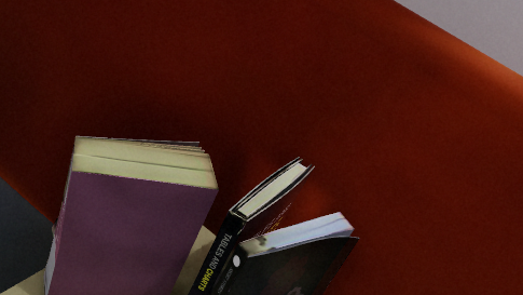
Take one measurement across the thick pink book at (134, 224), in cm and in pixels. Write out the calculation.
Physical span ≈ 14.4 cm
Edge pixels: (55, 221), (200, 228)
Span in the image = √((200 - 55)² + (228 - 221)²) = 145 px
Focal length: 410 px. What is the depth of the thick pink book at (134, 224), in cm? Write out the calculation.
Depth = focal length · physical span / span in the image = 410 · 14.4 / 145 = 40.7 cm
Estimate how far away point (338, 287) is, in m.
0.55
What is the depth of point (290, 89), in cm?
47.8
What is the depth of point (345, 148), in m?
0.47
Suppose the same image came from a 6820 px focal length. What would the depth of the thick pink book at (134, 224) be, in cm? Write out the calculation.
Depth = focal length · physical span / span in the image = 6820 · 14.4 / 145 = 677.3 cm
